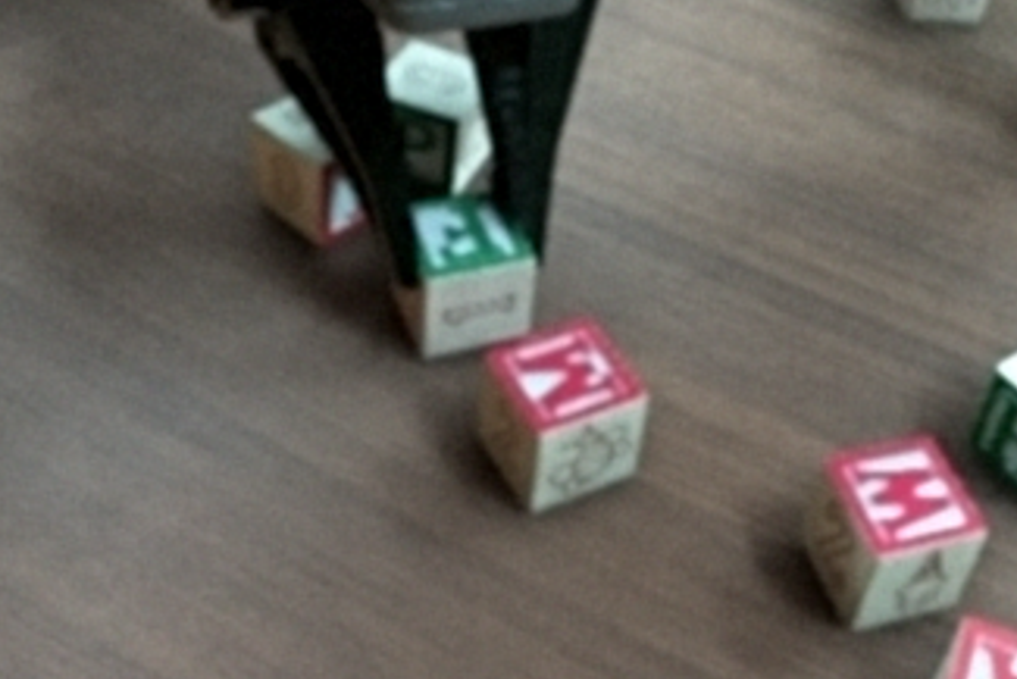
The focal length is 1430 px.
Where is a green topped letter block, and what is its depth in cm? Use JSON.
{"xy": [474, 267], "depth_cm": 37.2}
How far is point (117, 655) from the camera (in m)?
0.308
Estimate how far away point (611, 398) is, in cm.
34.7
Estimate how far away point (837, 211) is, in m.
0.467
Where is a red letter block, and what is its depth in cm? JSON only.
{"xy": [927, 539], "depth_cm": 33.1}
